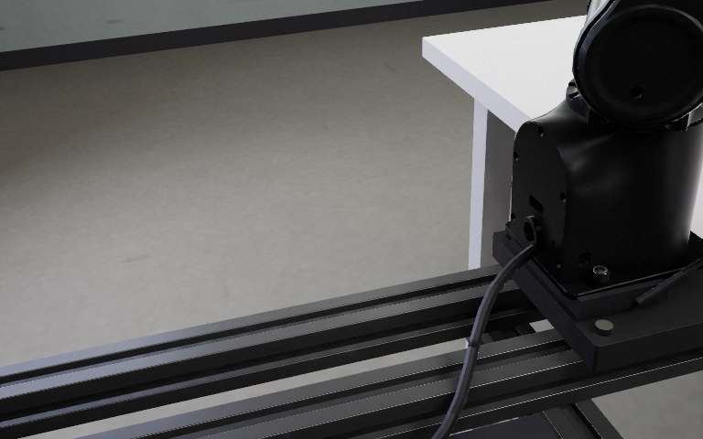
- Any idea how far the surface at x=633, y=188 is from the wire at pixel x=463, y=385? No need to be exact.
- 5 in
- Order the surface at x=480, y=270 and the wire at pixel x=463, y=385 by distance to the camera: which is closest?
- The wire at pixel x=463, y=385
- distance camera the surface at x=492, y=184
No need to be exact.
- 35 in
- Depth comparison between the surface at x=664, y=414 and the surface at x=633, y=188: which is farther?
- The surface at x=664, y=414
- As seen in the photo, which lies farther from the camera: the surface at x=596, y=198 or the surface at x=519, y=215?
- The surface at x=519, y=215
